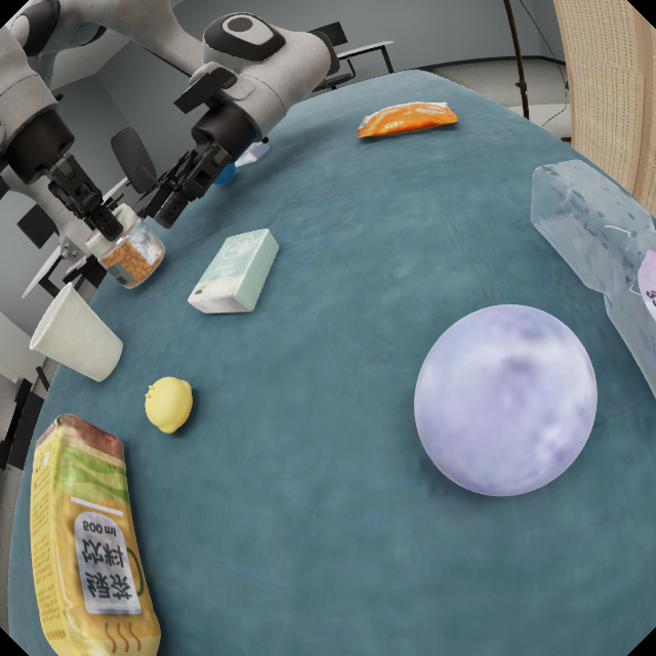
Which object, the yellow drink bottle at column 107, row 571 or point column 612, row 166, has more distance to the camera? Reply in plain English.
Measured from the camera, the farther of the yellow drink bottle at column 107, row 571 and point column 612, row 166 is point column 612, row 166.
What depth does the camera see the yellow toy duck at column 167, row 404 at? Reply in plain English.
By my estimate, the yellow toy duck at column 167, row 404 is 156 mm from the camera.
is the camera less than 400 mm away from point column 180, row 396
yes
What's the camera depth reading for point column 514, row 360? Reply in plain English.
The range from the camera to point column 514, row 360 is 64 mm.
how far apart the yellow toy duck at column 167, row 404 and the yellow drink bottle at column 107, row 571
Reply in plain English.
From the yellow toy duck at column 167, row 404 to the yellow drink bottle at column 107, row 571 it is 106 mm.
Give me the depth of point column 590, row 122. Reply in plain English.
Point column 590, row 122 sits 637 mm from the camera.
